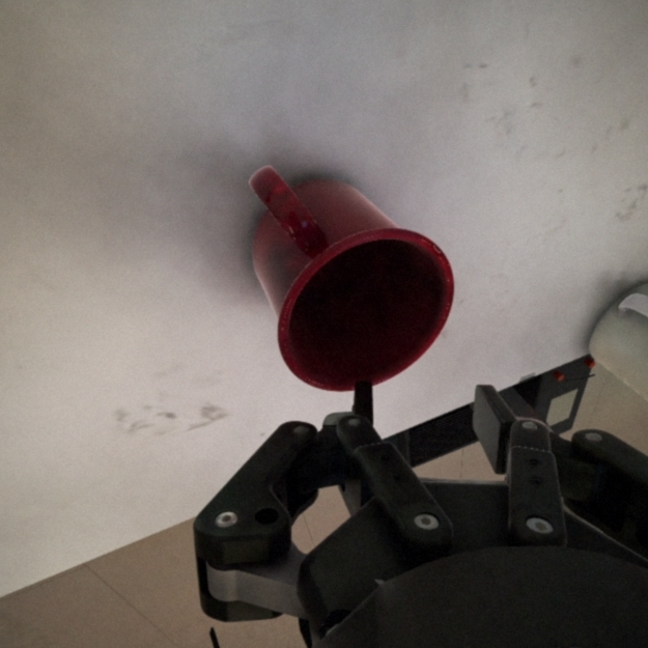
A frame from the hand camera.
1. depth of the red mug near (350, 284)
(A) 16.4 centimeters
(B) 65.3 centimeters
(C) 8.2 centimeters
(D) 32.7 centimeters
D
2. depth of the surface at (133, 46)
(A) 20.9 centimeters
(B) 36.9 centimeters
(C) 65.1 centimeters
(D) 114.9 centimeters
A
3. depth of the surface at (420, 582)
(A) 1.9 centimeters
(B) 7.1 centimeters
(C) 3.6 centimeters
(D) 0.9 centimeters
B
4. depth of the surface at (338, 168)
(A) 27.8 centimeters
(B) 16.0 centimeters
A
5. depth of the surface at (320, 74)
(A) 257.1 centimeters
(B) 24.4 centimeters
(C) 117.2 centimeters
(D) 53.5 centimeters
B
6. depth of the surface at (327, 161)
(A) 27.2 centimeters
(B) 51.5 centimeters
A
